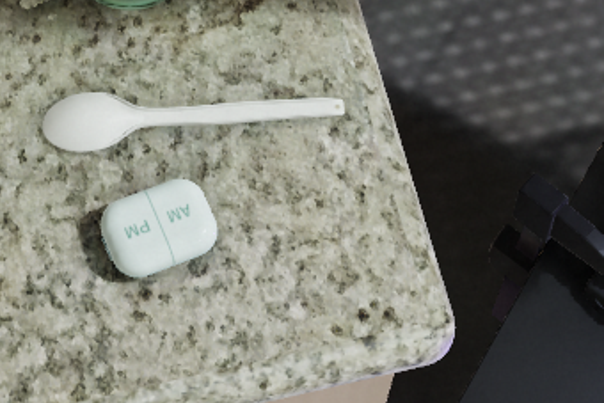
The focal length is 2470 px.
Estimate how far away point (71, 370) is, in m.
1.340
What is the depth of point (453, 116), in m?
2.422
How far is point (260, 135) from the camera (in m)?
1.390
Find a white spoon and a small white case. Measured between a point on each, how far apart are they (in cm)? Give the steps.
White spoon: at (70, 128), depth ≈ 138.6 cm
Small white case: at (153, 229), depth ≈ 134.7 cm
Difference across the image ≈ 7.0 cm
Depth difference = 138.6 − 134.7 = 3.9 cm
Straight-line distance = √(difference across the image² + depth difference²) = √(7.0² + 3.9²) = 8.0 cm
